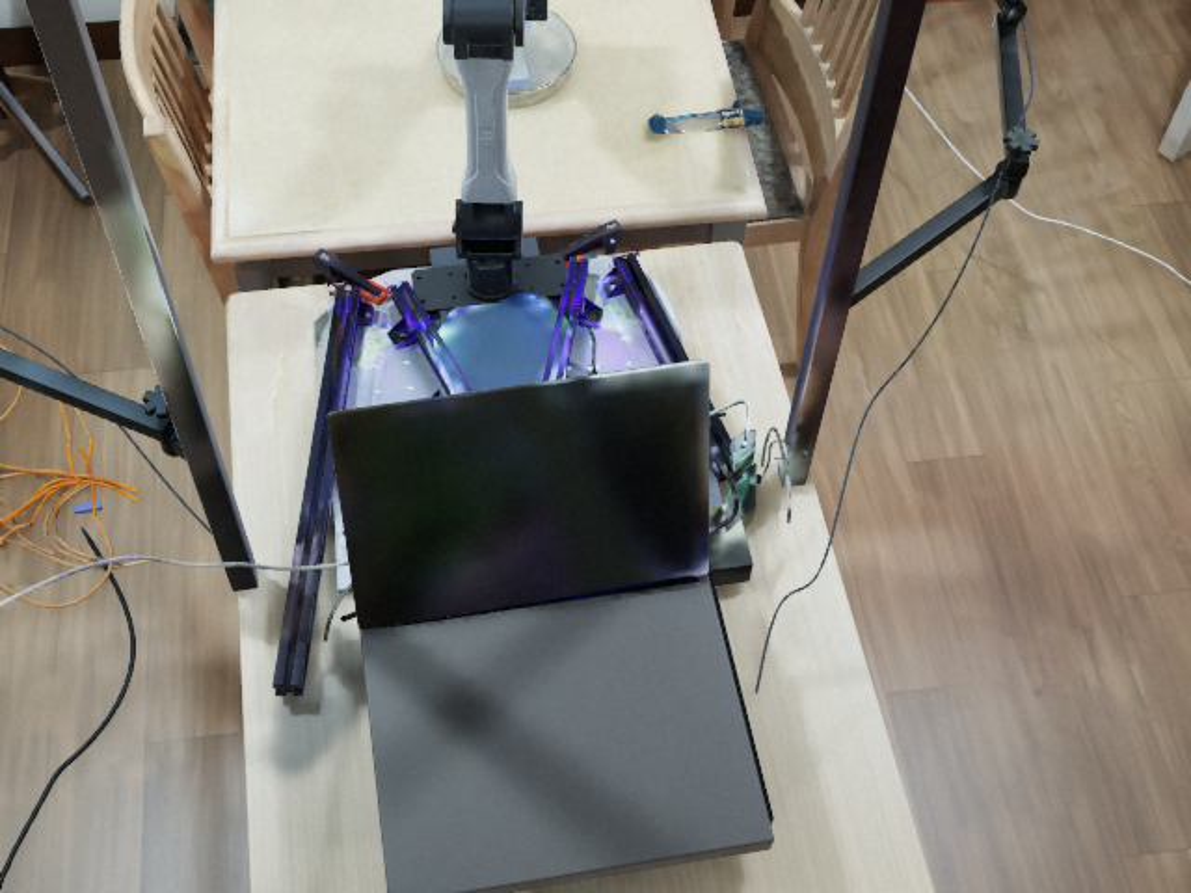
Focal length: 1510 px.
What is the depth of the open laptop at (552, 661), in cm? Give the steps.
Real span ≈ 47.4 cm
Edge pixels: (515, 385), (582, 881)
Span in the image = sqrt((582 - 515)^2 + (881 - 385)^2) = 501 px
Distance = focal length * real span / span in the image = 1510 * 47.4 / 501 = 142.9 cm
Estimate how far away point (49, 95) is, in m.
3.126
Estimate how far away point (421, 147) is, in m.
2.141
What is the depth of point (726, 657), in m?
1.541
